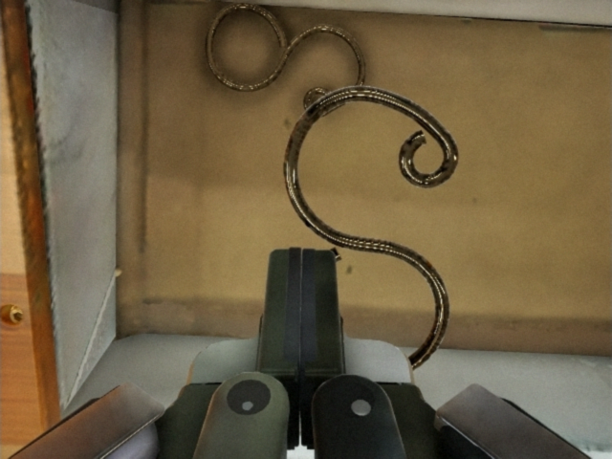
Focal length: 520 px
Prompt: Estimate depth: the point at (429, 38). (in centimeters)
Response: Roughly 22.9 centimeters.

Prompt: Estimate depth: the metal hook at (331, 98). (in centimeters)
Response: Roughly 11.4 centimeters.

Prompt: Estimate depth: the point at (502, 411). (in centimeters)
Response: Roughly 7.3 centimeters.

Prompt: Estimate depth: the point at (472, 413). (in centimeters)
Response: Roughly 7.3 centimeters.

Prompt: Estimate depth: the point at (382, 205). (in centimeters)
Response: Roughly 24.1 centimeters.

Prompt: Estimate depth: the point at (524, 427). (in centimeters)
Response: Roughly 7.1 centimeters.

